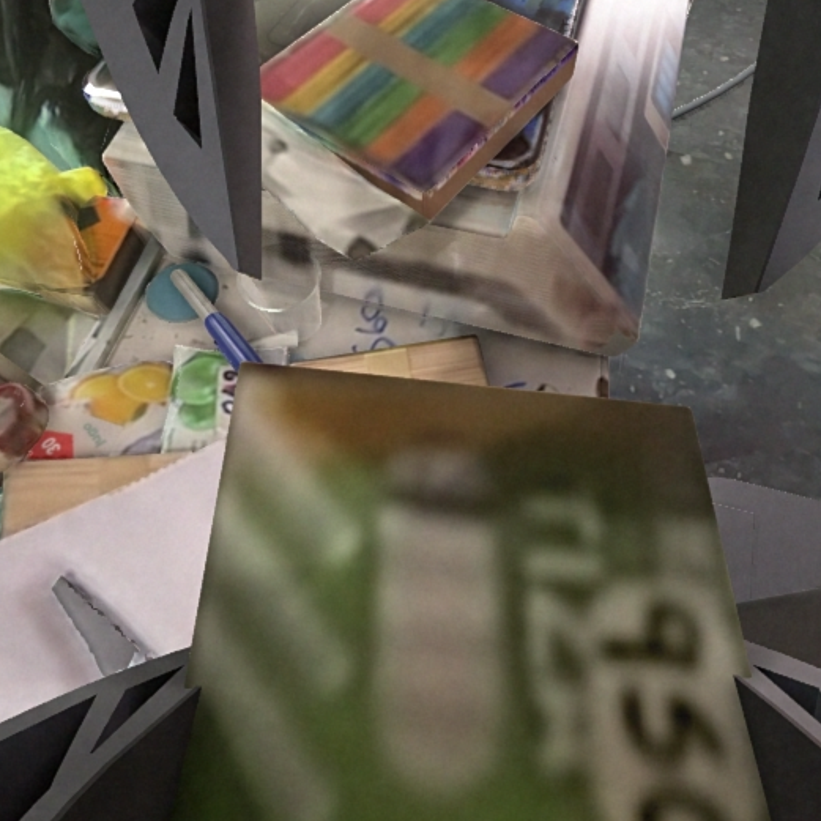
Query: Identify whether the fruit drink packet at (81, 401) is left or right of the gripper in the image.
Result: Left, judging by the image.
Query: Tell me whether the jaws would still fall short of the fruit drink packet at (81, 401) once pushed 40 cm along their axis. (Y/N)
Result: N
